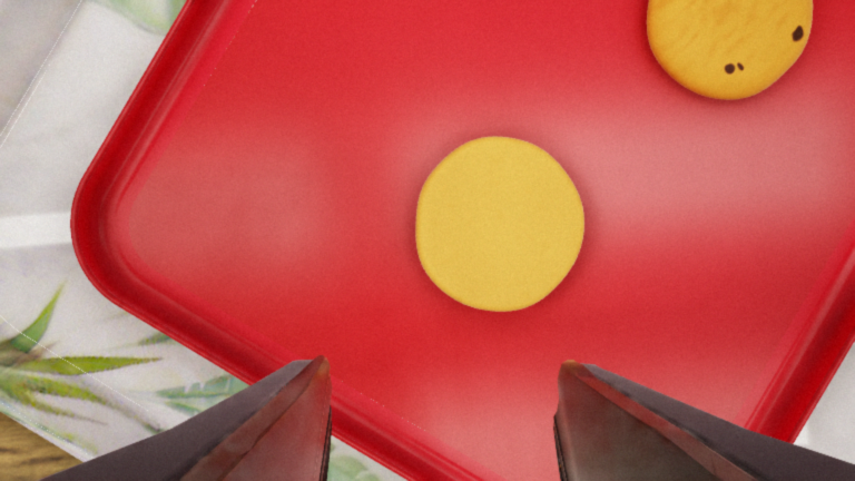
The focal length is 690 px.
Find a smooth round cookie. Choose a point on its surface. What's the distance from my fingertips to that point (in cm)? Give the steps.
Where the fingertips would meet: pixel (446, 343), depth ≈ 9.3 cm
Smooth round cookie: pixel (485, 207), depth ≈ 17.2 cm
Forward = object depth - fingertip depth = 17.2 - 9.3 = 7.9 cm
Right of the fingertips ≈ 1.2 cm
Down from the fingertips ≈ -2.2 cm
Straight-line distance = √(forward² + right² + down²) = √(7.9² + 1.2² + (-2.2)²) = 8.3 cm
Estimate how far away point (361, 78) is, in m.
0.183
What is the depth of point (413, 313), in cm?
18.3
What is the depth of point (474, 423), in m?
0.183
